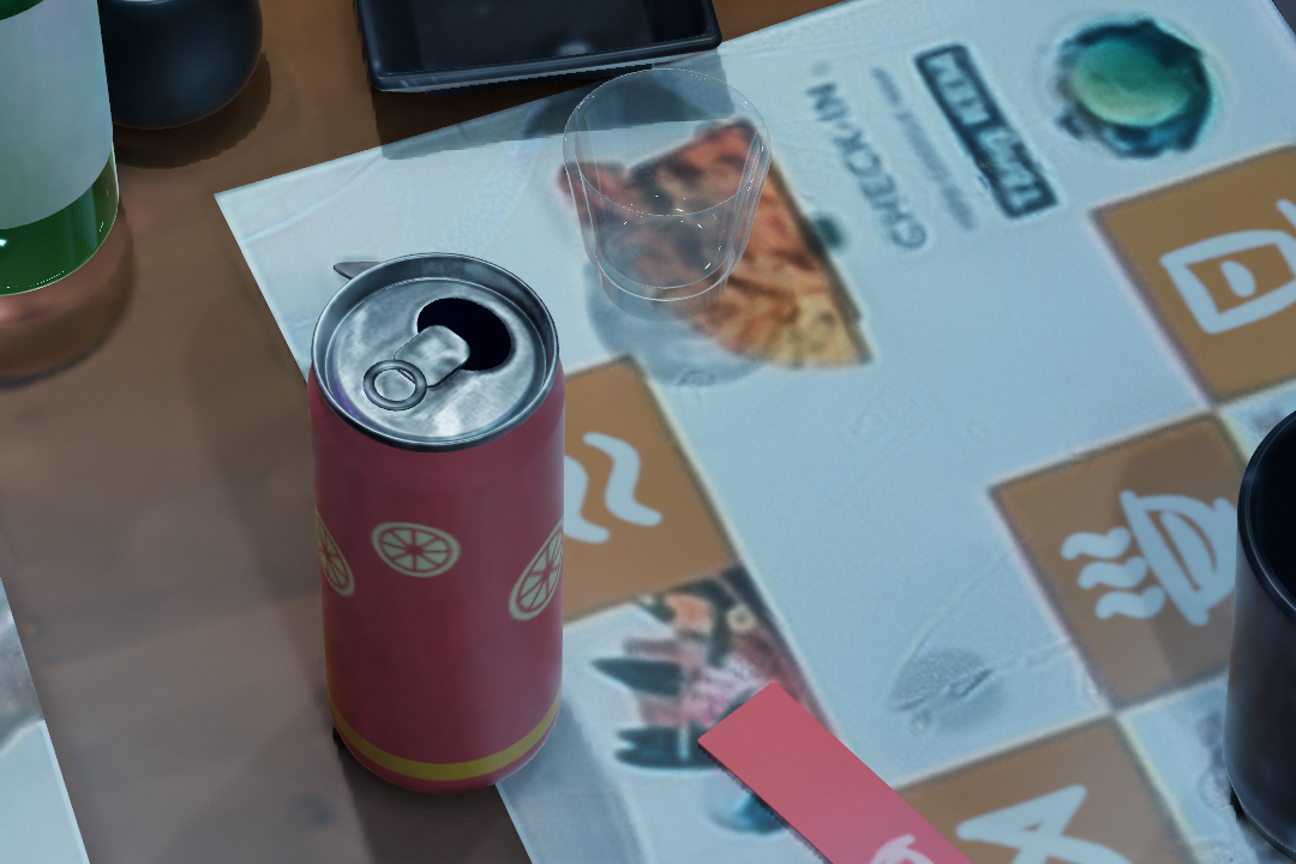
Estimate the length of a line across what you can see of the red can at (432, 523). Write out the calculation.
True span ≈ 5.6 cm
Opposite edges: (315, 523), (563, 523)
Span in the image = 563 − 315 = 248 px
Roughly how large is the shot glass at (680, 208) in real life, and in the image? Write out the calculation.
True span ≈ 6.5 cm
Opposite edges: (648, 69), (704, 310)
Span in the image = √((704 − 648)² + (310 − 69)²) = 247 px
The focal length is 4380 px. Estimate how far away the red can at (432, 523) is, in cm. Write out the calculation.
Distance from the camera = focal length × true span ÷ span in the image = 4380 × 5.6 ÷ 248 = 98.9 cm
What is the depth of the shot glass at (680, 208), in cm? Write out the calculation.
Distance from the camera = focal length × true span ÷ span in the image = 4380 × 6.5 ÷ 247 = 115.3 cm
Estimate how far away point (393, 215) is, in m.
1.17
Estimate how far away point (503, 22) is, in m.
1.21
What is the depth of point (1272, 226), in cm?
118.1
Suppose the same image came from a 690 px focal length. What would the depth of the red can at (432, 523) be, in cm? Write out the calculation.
Distance from the camera = focal length × true span ÷ span in the image = 690 × 5.6 ÷ 248 = 15.6 cm
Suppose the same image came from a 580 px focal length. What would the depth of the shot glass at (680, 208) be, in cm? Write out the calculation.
Distance from the camera = focal length × true span ÷ span in the image = 580 × 6.5 ÷ 247 = 15.3 cm
